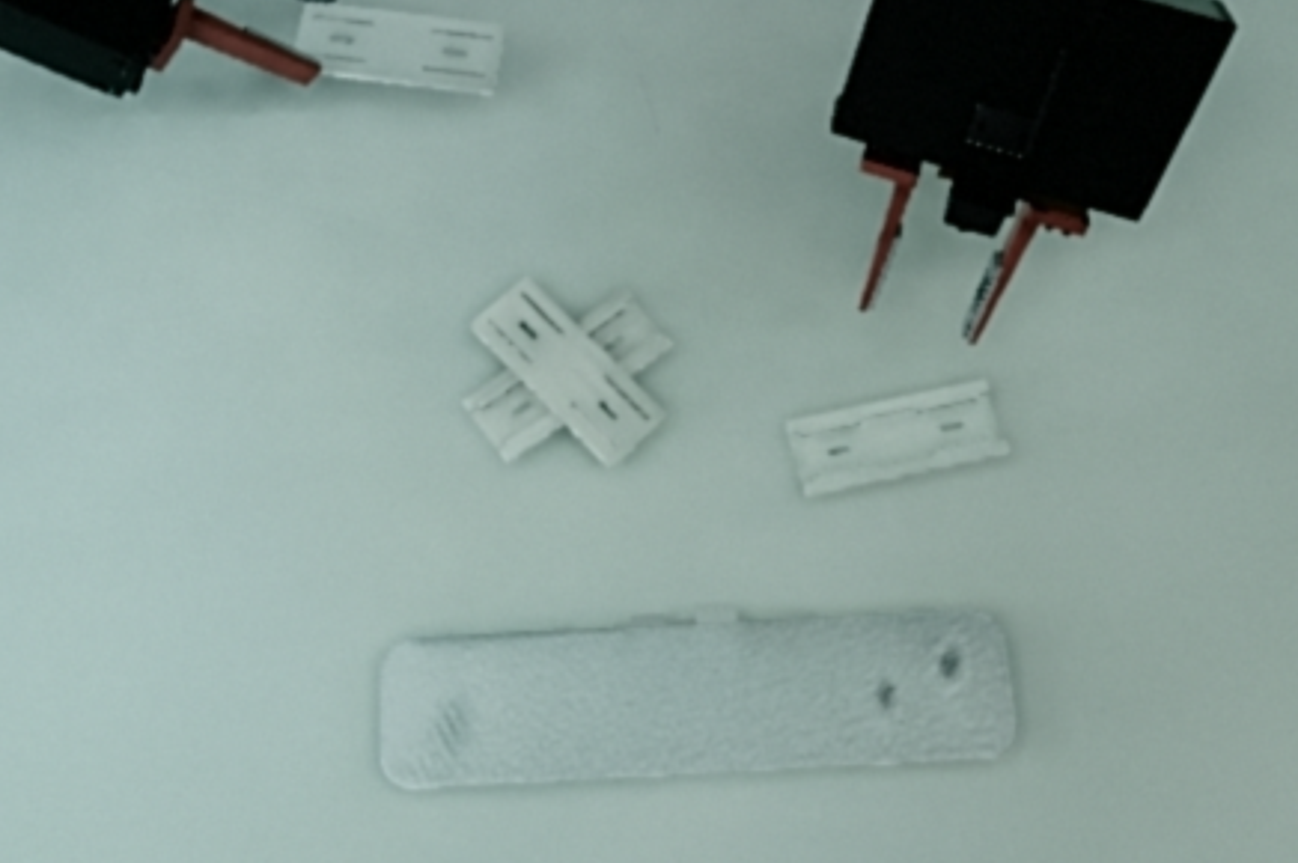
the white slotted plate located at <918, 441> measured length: 10.7 cm
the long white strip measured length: 30.4 cm
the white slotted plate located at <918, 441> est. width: 4.2 cm
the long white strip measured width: 7.4 cm
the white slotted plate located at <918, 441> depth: 67.0 cm
